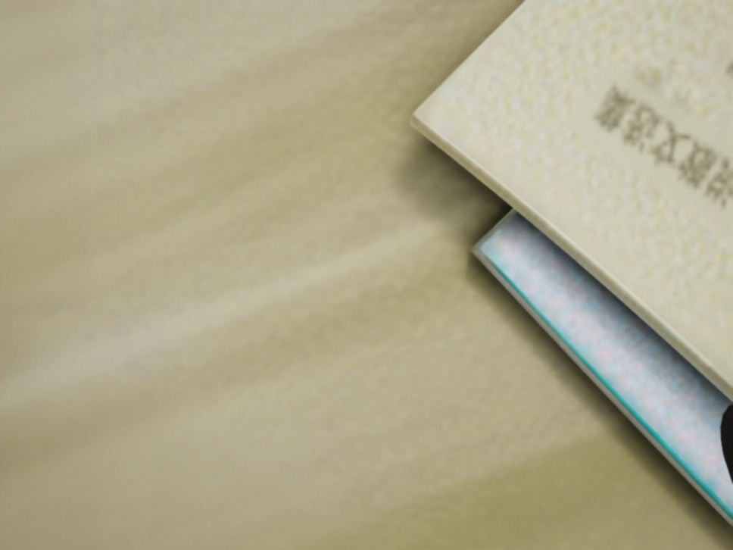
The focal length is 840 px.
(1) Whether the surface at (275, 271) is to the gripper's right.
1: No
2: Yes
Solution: 1
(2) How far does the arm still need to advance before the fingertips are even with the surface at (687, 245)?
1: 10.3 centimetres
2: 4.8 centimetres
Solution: 1
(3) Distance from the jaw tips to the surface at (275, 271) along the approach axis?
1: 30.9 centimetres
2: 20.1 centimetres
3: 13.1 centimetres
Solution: 3
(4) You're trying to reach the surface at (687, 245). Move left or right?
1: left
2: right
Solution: 2
